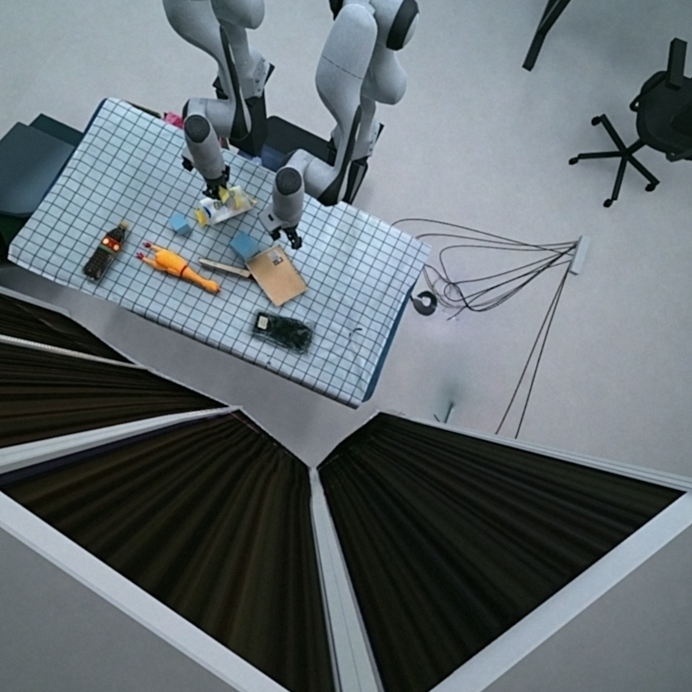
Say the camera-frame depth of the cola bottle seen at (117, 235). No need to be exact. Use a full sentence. The cola bottle seen at (117, 235) has a depth from the camera of 129 centimetres.
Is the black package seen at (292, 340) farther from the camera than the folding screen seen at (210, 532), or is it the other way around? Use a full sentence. Of the black package seen at (292, 340) and the folding screen seen at (210, 532), the more distant from the viewpoint is the black package.
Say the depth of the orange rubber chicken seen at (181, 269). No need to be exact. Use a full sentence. The camera is separated from the orange rubber chicken seen at (181, 269) by 132 centimetres.
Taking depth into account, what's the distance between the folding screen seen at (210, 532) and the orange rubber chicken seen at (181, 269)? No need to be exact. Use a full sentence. From the folding screen seen at (210, 532) to the orange rubber chicken seen at (181, 269) it is 103 centimetres.
